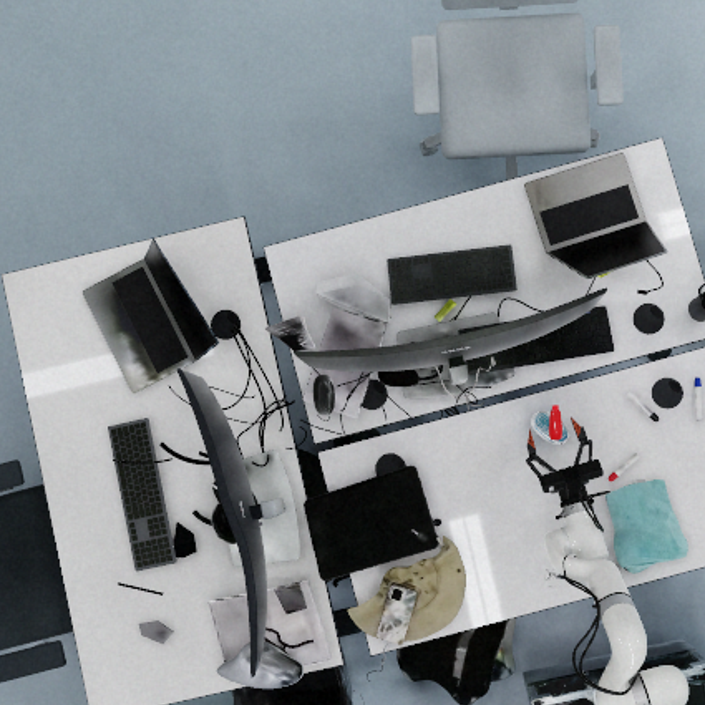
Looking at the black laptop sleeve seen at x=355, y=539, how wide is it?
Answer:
0.8 ft
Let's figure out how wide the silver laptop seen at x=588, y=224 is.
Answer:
1.0 ft
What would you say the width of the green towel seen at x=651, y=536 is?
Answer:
0.6 ft
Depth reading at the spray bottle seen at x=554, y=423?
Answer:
11.7 ft
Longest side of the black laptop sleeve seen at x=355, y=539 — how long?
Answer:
1.1 ft
